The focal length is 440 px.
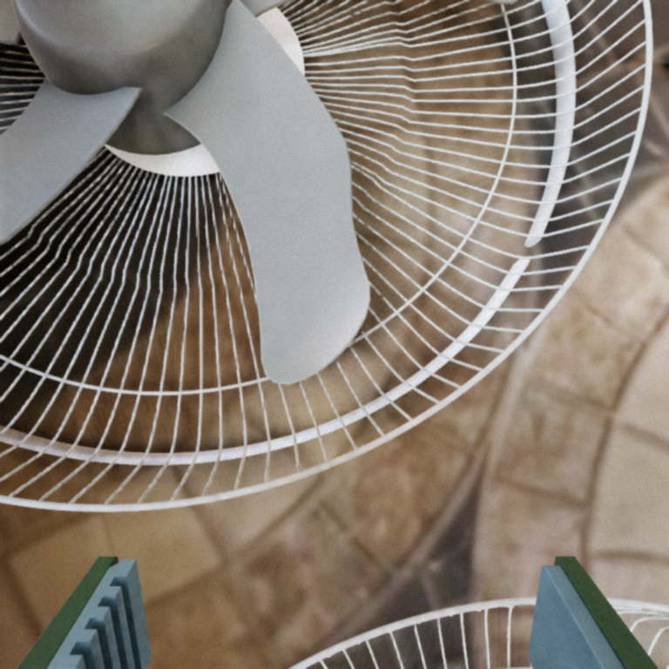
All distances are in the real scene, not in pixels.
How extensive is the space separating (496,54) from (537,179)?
0.080m

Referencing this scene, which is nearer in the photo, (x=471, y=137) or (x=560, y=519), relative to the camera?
(x=560, y=519)

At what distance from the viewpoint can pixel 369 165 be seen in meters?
0.239

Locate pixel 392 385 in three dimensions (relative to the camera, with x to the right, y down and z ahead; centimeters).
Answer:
(2.9, 2.5, 21.7)

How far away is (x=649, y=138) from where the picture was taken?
0.244 metres

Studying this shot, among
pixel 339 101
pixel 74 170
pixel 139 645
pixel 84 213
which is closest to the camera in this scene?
pixel 139 645

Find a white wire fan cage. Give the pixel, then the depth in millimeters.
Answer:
[275,26], 246 millimeters

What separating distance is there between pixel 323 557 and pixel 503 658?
0.297 feet

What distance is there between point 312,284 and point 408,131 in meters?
0.118

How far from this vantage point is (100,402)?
0.701 ft

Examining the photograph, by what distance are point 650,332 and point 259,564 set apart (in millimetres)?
223

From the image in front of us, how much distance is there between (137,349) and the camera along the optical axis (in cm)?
21.9

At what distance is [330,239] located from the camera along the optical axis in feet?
0.597

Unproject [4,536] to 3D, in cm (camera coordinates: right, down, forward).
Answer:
(-15.1, 9.2, 20.2)

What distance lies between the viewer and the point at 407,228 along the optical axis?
0.232 metres

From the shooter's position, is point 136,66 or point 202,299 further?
point 202,299

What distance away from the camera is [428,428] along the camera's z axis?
8.42 inches

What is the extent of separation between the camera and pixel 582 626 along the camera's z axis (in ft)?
0.227
